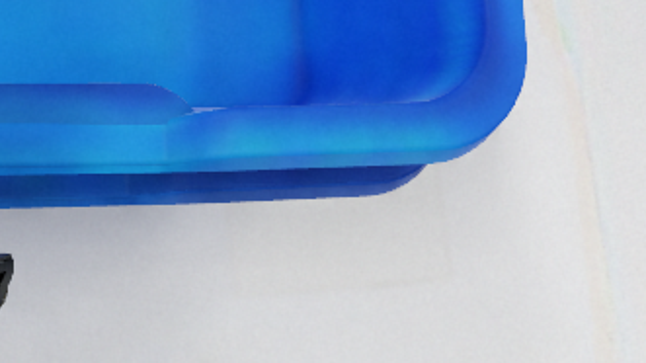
Input: What's the camera depth reading for the spot at pixel <248, 10>?
1) 0.33 m 2) 0.18 m 3) 0.62 m 4) 1.16 m
Output: 1
Input: 0.6 m — is the spot at pixel <463, 55> closer than that to the camera?
1) Yes 2) No
Output: 1
Input: Which is further off, the spot at pixel <410, 98> or the spot at pixel <586, 233>?
1) the spot at pixel <410, 98> 2) the spot at pixel <586, 233>
Output: 2
Input: What is the depth value of the spot at pixel <442, 166>?
1) 0.39 m 2) 1.13 m 3) 0.66 m 4) 1.93 m
Output: 1
Input: Is it the spot at pixel <475, 30> or the spot at pixel <576, 194> that's closer to the camera?
1) the spot at pixel <576, 194> 2) the spot at pixel <475, 30>
Output: 2
Input: Can you measure the spot at pixel <475, 30> to the spot at pixel <442, 166>?
1) 0.08 m 2) 0.03 m 3) 0.05 m 4) 0.12 m
Output: 4
